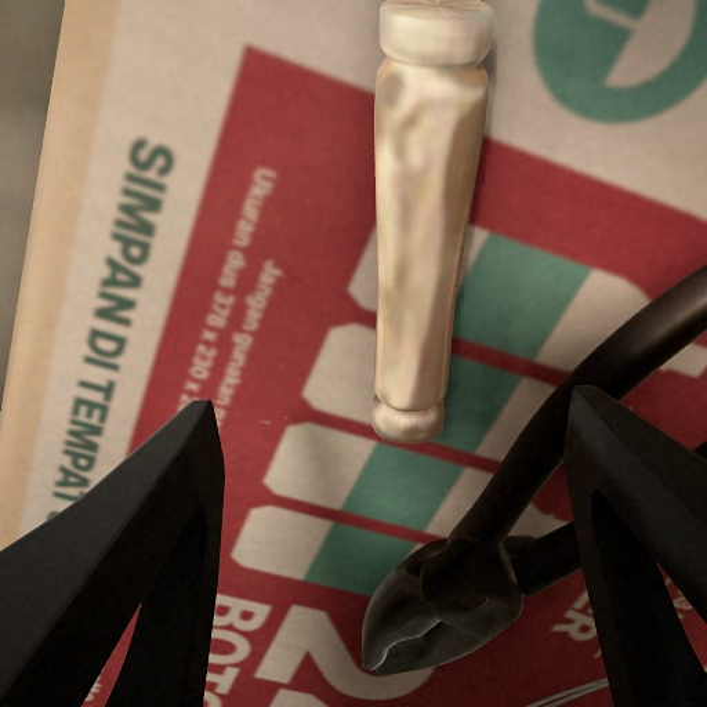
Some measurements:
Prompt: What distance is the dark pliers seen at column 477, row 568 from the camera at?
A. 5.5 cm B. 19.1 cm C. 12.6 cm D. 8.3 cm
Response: B.

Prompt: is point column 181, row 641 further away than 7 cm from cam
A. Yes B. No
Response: A.

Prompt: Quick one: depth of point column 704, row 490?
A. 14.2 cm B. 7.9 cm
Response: B.

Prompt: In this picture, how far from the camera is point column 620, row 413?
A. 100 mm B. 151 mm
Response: A.

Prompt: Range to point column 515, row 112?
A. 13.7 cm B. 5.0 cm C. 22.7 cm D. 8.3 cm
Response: A.

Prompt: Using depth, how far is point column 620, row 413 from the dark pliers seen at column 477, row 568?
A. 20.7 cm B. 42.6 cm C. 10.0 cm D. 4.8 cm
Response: C.

